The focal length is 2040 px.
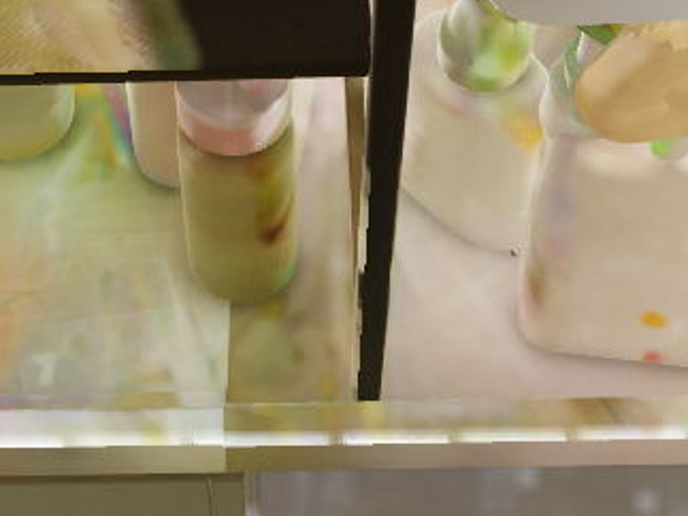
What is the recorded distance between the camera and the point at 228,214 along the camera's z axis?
1000 millimetres

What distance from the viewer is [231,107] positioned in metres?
0.933

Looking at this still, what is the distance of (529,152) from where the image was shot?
40.36 inches

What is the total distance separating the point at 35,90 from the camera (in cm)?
107.0

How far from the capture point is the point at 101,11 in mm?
806

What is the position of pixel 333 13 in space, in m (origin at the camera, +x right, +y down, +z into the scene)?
(-0.004, -0.096, 0.807)

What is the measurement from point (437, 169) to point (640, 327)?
0.430ft

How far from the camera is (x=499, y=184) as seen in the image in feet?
3.437

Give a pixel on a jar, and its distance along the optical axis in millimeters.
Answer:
(258,180), 977 millimeters

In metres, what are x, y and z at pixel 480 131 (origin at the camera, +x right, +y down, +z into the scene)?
(0.067, -0.063, 1.019)

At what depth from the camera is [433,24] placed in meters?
1.031

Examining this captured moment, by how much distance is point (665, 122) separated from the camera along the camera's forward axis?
84.2 cm
